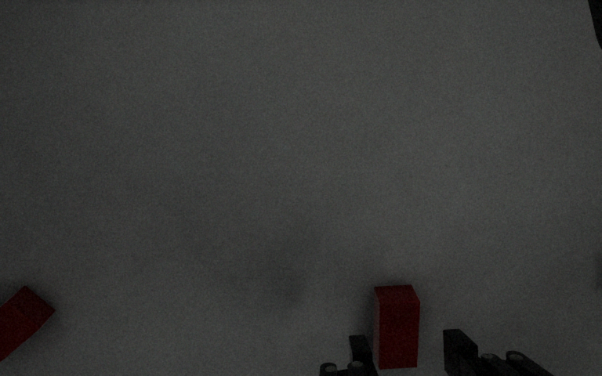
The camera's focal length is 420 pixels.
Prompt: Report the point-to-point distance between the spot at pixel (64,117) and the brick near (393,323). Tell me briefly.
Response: approx 18.0 centimeters

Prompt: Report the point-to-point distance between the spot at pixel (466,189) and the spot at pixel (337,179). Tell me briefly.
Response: approx 6.3 centimeters

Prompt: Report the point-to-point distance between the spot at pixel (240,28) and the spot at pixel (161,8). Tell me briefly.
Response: approx 3.3 centimeters

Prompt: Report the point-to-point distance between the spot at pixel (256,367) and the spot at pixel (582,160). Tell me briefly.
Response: approx 19.6 centimeters

